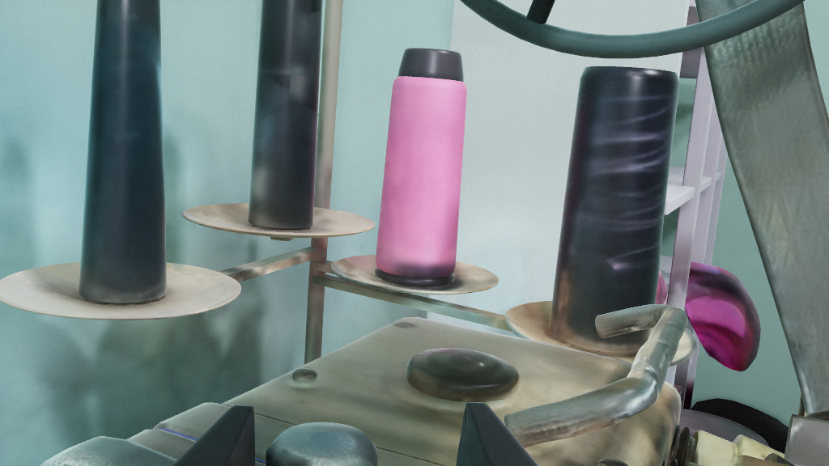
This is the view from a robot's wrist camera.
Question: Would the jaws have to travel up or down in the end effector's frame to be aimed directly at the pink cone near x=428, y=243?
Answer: down

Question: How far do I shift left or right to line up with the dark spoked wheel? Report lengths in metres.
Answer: right by 0.049

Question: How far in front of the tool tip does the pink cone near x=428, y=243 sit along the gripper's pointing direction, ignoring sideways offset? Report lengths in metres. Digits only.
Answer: 0.381

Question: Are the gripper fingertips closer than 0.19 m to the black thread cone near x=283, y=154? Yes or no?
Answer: no

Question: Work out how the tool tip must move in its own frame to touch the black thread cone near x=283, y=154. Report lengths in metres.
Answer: left by 0.069, down by 0.106 and forward by 0.360

